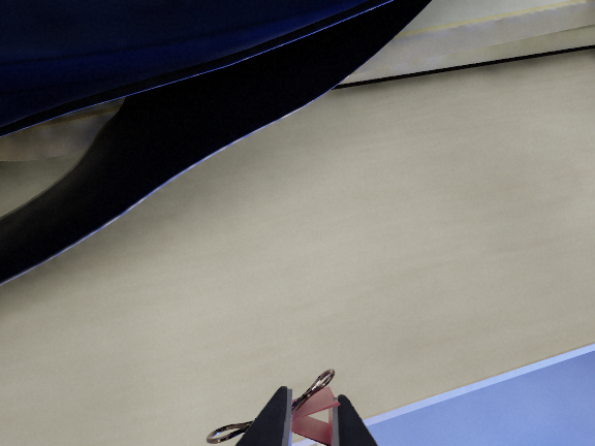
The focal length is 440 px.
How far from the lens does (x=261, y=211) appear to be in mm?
216

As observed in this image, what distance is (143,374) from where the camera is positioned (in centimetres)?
17.4

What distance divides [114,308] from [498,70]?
26.2cm

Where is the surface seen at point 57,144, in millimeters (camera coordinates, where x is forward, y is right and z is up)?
(175, -93, 31)

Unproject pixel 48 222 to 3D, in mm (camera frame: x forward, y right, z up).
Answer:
(154, -85, 0)

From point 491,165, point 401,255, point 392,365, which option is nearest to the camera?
point 392,365

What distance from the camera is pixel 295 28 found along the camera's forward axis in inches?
5.17

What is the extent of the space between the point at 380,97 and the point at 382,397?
0.564 ft

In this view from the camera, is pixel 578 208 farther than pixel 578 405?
No

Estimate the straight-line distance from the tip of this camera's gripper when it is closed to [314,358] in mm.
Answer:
101

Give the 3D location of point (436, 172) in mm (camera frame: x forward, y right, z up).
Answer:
(229, 74, 27)

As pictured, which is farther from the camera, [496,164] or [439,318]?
[496,164]

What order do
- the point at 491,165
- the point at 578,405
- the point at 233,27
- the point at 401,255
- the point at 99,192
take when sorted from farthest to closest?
1. the point at 578,405
2. the point at 491,165
3. the point at 401,255
4. the point at 99,192
5. the point at 233,27

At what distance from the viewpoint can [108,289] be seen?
19.4 cm

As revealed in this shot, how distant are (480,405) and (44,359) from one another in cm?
89.1

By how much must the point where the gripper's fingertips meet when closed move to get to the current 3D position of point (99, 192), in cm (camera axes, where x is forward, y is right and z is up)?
(7.3, -6.9, 4.6)

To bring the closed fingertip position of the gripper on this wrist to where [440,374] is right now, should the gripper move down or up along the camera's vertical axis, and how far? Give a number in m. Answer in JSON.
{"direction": "down", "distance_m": 0.026}

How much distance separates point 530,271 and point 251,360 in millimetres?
133

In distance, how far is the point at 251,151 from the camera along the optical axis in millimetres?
237

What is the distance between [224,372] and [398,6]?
0.525 ft

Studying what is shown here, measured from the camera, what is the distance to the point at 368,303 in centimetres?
19.0

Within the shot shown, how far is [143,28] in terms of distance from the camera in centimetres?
11.8

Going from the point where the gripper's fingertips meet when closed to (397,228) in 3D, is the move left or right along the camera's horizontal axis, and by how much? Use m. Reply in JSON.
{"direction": "right", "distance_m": 0.047}

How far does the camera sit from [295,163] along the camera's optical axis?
0.763 feet

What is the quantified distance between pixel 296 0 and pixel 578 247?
6.90 inches

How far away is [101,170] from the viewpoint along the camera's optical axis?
15.8 cm

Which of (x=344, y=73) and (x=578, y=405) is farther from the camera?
(x=578, y=405)
